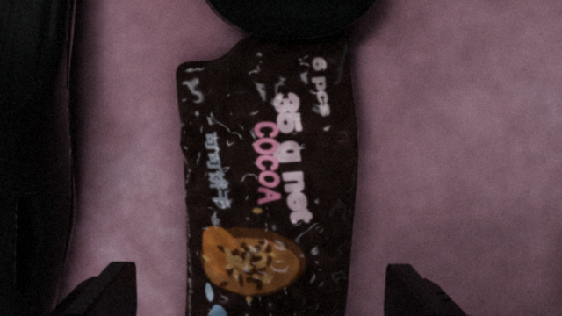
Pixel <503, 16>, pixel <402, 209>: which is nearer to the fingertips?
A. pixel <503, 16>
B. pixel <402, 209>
B.

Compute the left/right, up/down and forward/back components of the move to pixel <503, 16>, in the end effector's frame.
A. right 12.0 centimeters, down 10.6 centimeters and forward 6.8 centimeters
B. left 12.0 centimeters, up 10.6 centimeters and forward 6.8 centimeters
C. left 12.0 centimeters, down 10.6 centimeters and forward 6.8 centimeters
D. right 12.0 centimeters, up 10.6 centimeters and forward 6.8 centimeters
D.

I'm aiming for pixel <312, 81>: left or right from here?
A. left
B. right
B.

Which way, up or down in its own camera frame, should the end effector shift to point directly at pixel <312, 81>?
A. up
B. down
A.

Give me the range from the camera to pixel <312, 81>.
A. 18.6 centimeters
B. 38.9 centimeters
A.

